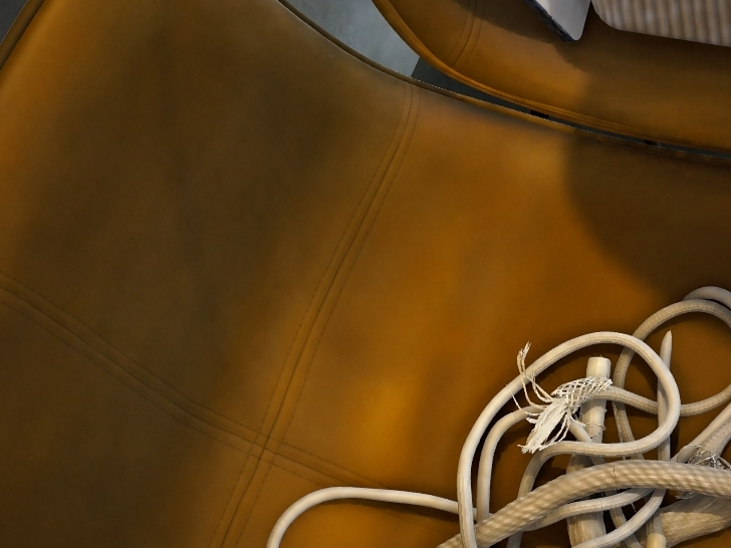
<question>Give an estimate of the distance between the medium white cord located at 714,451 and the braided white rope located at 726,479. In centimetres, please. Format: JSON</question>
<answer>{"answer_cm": 3.0}</answer>
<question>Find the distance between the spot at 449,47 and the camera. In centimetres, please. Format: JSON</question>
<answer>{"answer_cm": 82.2}</answer>
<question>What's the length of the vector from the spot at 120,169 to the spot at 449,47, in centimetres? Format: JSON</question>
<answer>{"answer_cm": 23.2}</answer>
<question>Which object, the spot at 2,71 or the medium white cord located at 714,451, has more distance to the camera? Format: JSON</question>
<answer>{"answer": "medium white cord located at 714,451"}</answer>
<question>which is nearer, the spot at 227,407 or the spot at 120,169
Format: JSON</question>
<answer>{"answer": "spot at 120,169"}</answer>
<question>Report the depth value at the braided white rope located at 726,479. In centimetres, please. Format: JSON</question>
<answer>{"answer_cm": 75.0}</answer>
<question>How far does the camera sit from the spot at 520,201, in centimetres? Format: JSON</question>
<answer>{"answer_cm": 83.4}</answer>
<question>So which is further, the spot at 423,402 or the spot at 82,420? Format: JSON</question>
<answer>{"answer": "spot at 423,402"}</answer>
